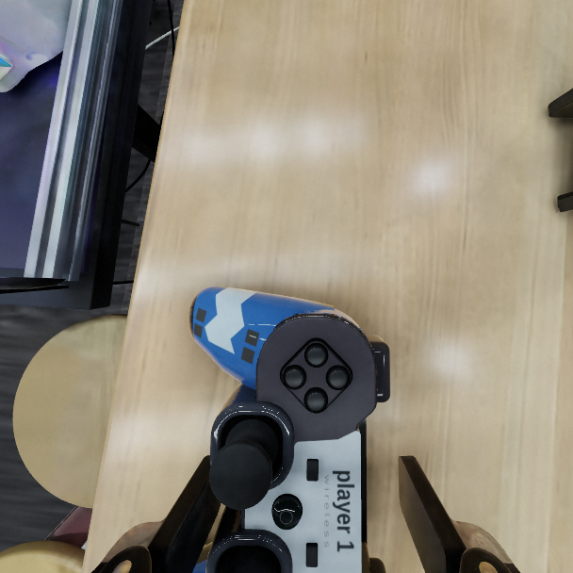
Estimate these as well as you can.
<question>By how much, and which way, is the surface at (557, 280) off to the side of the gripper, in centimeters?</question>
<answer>13.6 cm right.</answer>
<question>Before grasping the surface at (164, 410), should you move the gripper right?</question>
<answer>No.</answer>
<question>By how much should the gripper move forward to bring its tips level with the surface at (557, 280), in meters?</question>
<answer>Approx. 0.012 m.</answer>
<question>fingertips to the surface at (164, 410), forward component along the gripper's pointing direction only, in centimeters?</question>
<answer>Approx. 1.1 cm.</answer>
